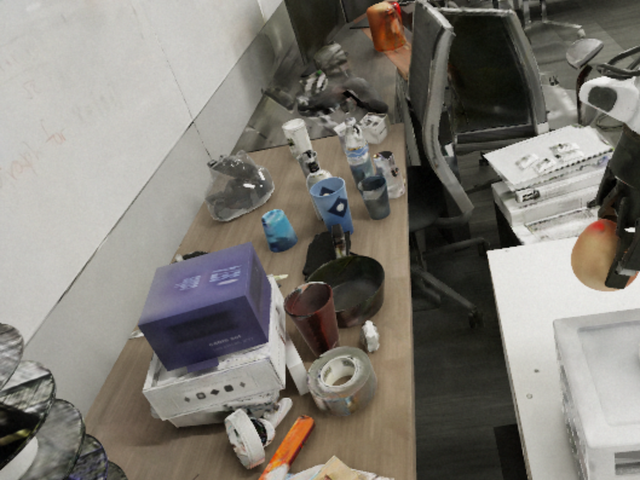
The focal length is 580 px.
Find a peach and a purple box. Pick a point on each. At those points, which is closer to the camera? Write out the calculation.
Peach: pixel (594, 271), depth ≈ 63.7 cm
Purple box: pixel (234, 304), depth ≈ 90.1 cm
Comparison: 63.7 < 90.1
Answer: peach
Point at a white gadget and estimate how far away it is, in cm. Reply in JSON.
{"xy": [241, 429], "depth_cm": 88.9}
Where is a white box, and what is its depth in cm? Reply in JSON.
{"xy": [167, 397], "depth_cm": 93.7}
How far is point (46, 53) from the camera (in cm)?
120.2
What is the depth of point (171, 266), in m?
1.013
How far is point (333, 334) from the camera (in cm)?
106.6
